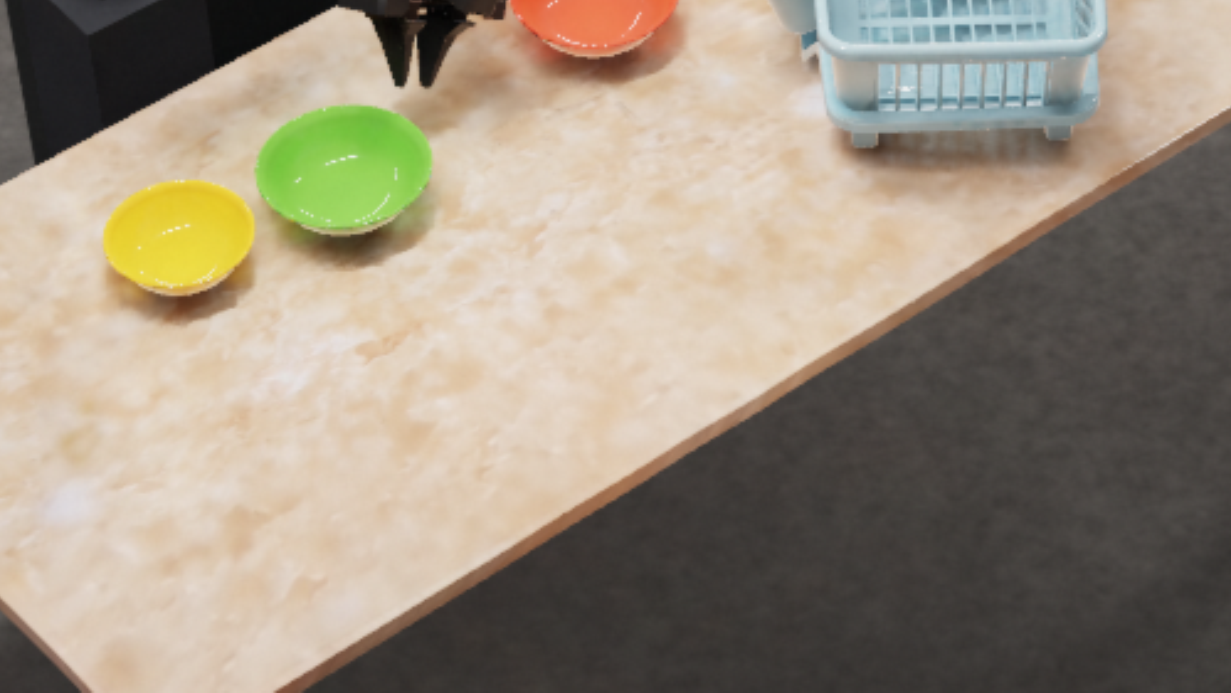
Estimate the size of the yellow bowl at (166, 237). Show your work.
Real size ≈ 12.9 cm
Opposite edges: (132, 280), (225, 187)
Size in the image = √((225 − 132)² + (280 − 187)²) = 132 px
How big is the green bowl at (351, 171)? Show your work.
Real size ≈ 17.2 cm
Opposite edges: (254, 168), (431, 168)
Size in the image = 431 − 254 = 177 px
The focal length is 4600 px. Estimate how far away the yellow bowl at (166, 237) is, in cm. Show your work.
Depth = focal length × real size / size in the image = 4600 × 12.9 / 132 = 449.5 cm
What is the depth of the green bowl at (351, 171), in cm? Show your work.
Depth = focal length × real size / size in the image = 4600 × 17.2 / 177 = 447.0 cm
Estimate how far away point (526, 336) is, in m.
4.35
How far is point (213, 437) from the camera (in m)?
4.27
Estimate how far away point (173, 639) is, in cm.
409.3
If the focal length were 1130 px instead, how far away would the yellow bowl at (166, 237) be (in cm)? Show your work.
Depth = focal length × real size / size in the image = 1130 × 12.9 / 132 = 110.4 cm
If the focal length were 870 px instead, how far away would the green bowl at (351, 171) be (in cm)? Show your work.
Depth = focal length × real size / size in the image = 870 × 17.2 / 177 = 84.5 cm
